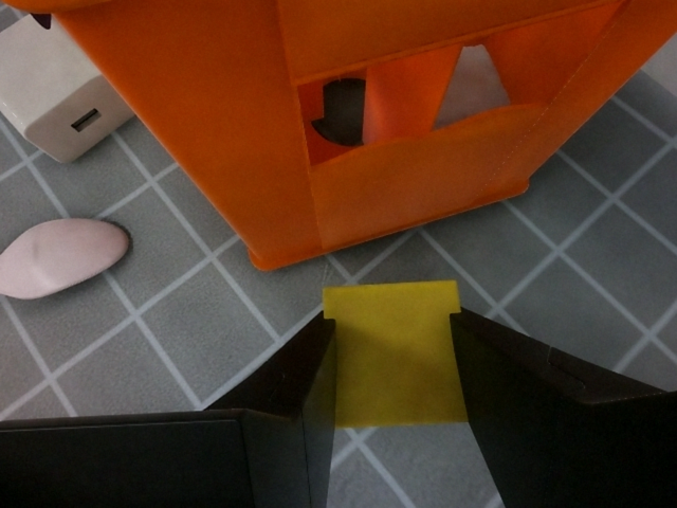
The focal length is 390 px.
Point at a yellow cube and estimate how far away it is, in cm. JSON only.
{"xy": [374, 373], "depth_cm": 9.4}
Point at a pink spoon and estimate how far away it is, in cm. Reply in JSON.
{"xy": [55, 258], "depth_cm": 15.5}
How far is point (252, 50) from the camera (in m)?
0.062
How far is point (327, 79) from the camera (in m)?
0.192
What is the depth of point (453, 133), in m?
0.106
